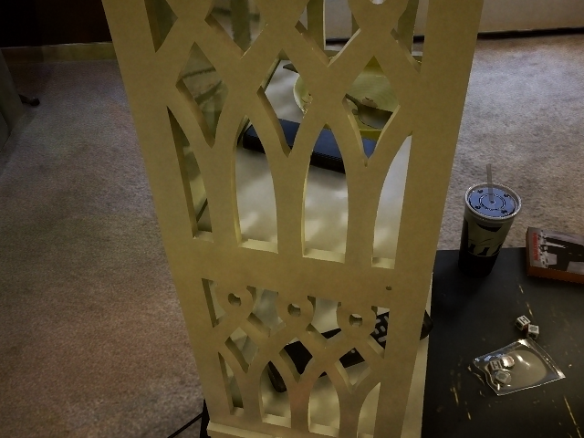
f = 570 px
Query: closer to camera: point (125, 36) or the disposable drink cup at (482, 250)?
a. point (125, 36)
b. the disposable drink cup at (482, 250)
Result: a.
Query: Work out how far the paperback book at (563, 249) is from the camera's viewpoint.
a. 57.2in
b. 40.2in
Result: b.
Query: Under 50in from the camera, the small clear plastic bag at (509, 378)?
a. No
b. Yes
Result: b.
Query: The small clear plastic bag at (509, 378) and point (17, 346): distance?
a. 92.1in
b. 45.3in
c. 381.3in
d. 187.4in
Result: b.
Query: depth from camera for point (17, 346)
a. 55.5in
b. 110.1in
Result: a.
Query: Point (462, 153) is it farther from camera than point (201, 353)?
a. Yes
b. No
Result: a.
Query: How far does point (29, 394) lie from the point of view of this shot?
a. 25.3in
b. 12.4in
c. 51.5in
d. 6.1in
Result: c.
